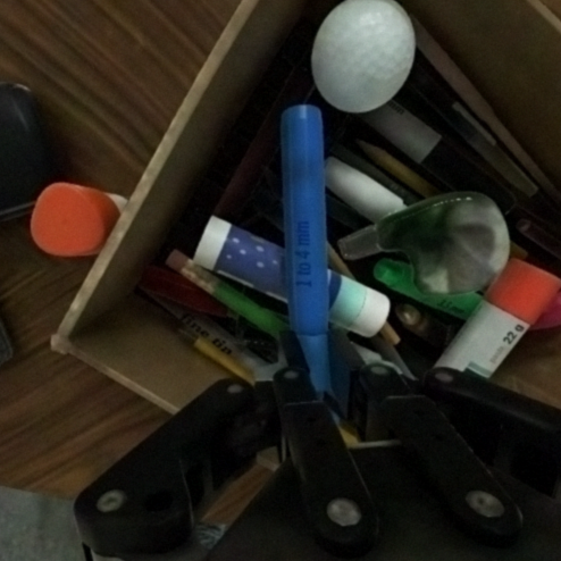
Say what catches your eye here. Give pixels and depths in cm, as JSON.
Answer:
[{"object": "blue glue stick", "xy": [233, 244], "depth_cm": 17.2}, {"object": "yellow pencil", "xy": [415, 178], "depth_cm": 21.0}, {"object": "white golf ball", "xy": [362, 47], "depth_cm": 15.9}, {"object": "orange capped glue stick", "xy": [493, 329], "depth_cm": 21.3}]

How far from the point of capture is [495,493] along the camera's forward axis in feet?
0.24

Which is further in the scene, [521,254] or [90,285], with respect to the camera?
[521,254]

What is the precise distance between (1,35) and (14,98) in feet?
0.17

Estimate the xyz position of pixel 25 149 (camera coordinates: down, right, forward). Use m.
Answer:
(-0.067, -0.131, 0.200)

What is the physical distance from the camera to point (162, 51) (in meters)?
0.23

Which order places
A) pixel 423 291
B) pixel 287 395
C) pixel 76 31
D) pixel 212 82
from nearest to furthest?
1. pixel 287 395
2. pixel 212 82
3. pixel 423 291
4. pixel 76 31

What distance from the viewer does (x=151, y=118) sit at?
237mm

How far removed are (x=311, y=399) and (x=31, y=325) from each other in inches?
8.72

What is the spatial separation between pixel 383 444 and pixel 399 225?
0.12 meters

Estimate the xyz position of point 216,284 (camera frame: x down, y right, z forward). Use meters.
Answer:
(0.003, -0.031, 0.185)

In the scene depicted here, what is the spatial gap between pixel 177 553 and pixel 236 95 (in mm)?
191

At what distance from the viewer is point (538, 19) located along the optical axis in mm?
153

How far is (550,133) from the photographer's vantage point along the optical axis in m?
0.20

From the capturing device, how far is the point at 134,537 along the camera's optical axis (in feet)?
0.23

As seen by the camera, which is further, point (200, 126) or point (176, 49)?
point (176, 49)

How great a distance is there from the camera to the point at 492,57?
18.0cm

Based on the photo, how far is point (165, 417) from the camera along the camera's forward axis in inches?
10.54
